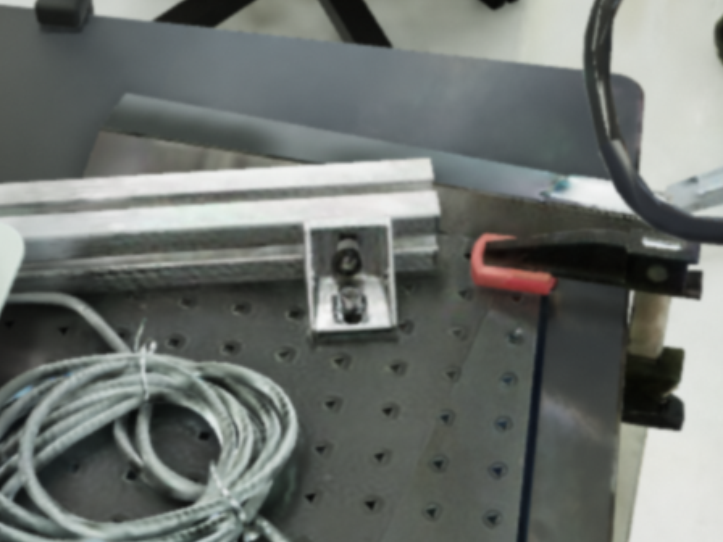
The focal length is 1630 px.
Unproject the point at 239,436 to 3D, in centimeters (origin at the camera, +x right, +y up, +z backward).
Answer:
(-5.0, -6.8, -67.3)

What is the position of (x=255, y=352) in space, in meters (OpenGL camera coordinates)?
(-0.048, -0.037, -0.738)

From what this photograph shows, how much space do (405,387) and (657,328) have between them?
13.5 cm

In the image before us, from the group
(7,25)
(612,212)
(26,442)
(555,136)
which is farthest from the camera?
(7,25)

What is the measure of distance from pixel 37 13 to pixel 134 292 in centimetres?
23.2

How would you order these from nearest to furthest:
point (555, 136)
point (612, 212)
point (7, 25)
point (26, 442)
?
1. point (26, 442)
2. point (612, 212)
3. point (555, 136)
4. point (7, 25)

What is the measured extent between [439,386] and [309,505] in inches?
3.40

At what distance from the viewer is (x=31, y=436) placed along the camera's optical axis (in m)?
0.67

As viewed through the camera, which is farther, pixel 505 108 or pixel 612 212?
pixel 505 108

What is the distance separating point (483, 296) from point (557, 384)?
0.06 m

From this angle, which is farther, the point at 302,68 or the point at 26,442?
the point at 302,68

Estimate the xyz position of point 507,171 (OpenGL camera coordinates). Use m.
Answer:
(0.074, 0.051, -0.828)

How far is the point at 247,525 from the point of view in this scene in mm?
654

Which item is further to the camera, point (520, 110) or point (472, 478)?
point (520, 110)

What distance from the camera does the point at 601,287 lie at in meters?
0.79

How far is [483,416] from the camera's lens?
71.2 cm

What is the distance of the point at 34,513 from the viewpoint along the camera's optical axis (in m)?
0.65

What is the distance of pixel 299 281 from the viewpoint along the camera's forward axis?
0.77 metres

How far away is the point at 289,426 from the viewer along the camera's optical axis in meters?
0.68

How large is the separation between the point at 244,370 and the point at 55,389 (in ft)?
0.26

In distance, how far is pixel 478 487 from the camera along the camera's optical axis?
685 mm

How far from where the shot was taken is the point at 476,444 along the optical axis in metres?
0.70

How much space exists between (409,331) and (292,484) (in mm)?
101
